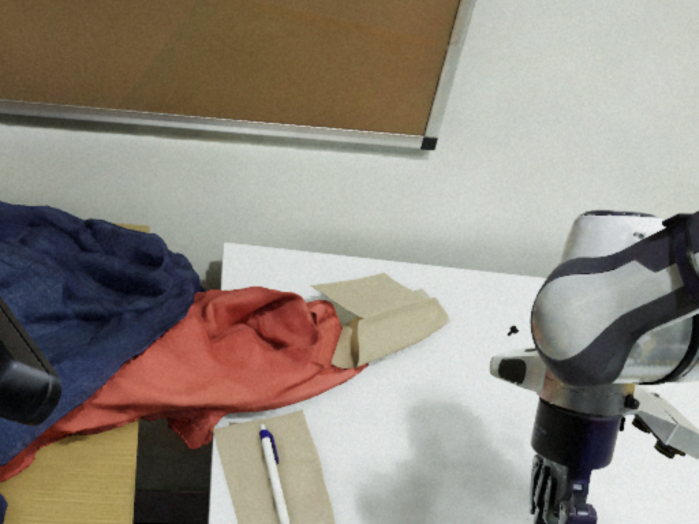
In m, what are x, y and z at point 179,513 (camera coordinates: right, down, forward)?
(-0.327, 0.485, 1.842)

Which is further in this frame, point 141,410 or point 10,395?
point 141,410

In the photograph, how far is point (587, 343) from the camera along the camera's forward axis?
735 mm

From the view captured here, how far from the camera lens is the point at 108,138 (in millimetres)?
1311

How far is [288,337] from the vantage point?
3.928 ft

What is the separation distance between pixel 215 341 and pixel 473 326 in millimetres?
377

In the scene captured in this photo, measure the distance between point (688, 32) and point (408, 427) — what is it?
636 mm

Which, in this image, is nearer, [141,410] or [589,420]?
[589,420]

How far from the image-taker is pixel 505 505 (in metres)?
1.129

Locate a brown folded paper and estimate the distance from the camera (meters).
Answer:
[399,325], 1.296 meters

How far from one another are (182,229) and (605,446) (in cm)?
74.6

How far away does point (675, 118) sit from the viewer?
1404 millimetres

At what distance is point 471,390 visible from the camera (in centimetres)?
126.8

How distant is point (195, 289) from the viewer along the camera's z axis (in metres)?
1.318

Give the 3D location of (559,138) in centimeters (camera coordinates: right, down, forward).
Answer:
(29.3, -17.2, 140.2)

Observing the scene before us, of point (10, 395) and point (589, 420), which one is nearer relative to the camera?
point (10, 395)

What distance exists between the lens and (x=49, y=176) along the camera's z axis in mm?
1337

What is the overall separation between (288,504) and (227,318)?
0.855 feet
